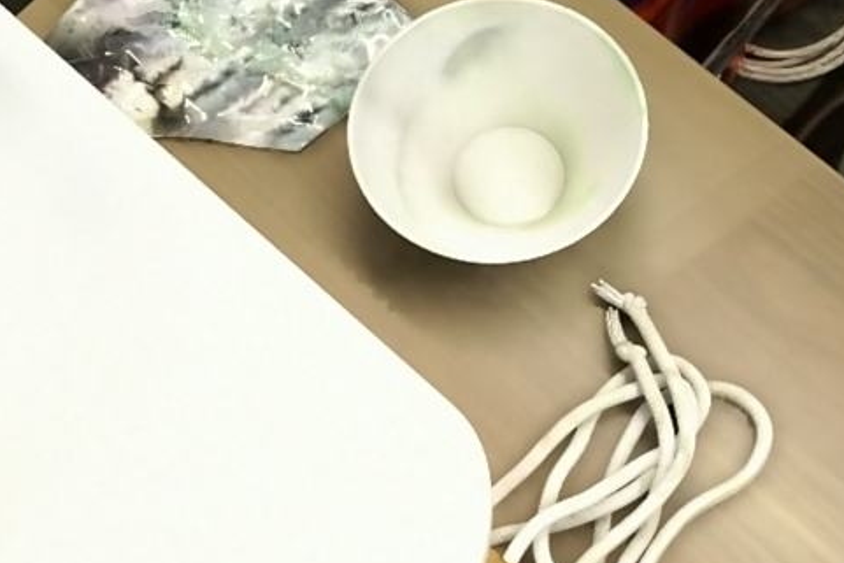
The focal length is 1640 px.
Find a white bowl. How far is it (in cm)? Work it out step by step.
Position in the image: (476, 141)
Endpoints: (347, 128), (647, 128)
Apparent size = 647 - 347 = 300 px
Real size: about 12.3 cm
Depth = focal length * real size / apparent size = 1640 * 12.3 / 300 = 67.2 cm
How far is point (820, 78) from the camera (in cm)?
188.4
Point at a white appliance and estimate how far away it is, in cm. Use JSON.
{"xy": [28, 390], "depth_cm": 38.5}
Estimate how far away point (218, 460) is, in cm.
37.3
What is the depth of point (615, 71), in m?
0.679
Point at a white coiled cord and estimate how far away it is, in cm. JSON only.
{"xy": [592, 502], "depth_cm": 64.9}
